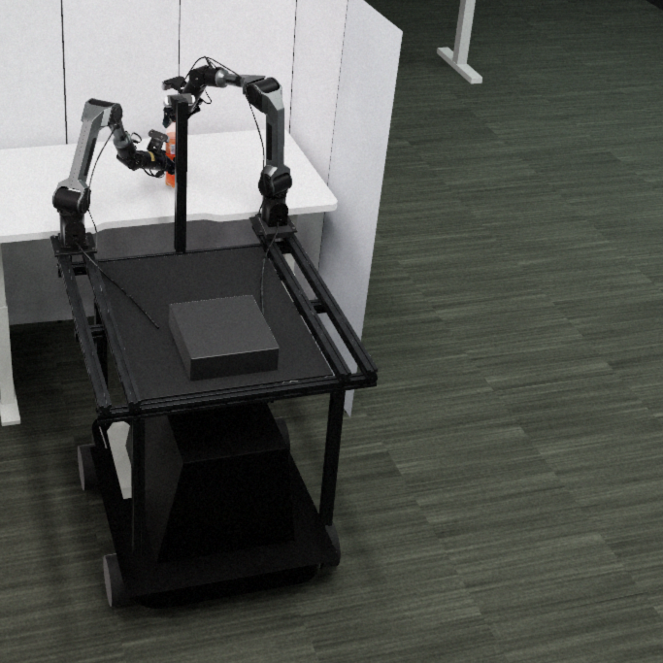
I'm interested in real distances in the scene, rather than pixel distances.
distance from pixel (51, 132) to pixel (485, 407) - 1.80 m
estimated depth of pixel (51, 132) - 4.05 m
pixel (485, 407) observed depth - 4.26 m
pixel (28, 312) vs pixel (640, 536) nearer camera - Pixel (640, 536)
pixel (367, 573) camera depth - 3.54 m
nearer to lens (pixel (376, 637) / pixel (326, 249)) - Pixel (376, 637)
